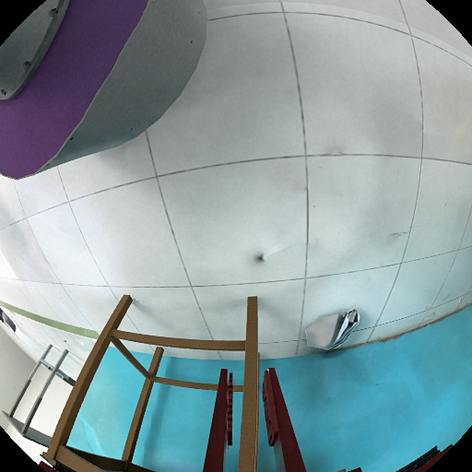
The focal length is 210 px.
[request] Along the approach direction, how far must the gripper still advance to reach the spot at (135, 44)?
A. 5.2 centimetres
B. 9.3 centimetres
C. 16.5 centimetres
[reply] B
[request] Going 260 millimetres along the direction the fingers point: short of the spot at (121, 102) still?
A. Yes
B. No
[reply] B
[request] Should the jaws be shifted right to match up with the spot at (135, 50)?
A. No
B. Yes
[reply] A
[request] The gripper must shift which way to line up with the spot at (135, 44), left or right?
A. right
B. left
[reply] B
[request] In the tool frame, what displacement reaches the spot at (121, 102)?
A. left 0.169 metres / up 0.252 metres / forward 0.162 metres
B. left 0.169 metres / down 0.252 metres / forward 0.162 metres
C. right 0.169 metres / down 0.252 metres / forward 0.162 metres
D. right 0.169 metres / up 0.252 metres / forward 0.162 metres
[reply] A
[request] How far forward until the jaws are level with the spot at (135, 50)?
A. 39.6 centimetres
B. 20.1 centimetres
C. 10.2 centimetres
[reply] C
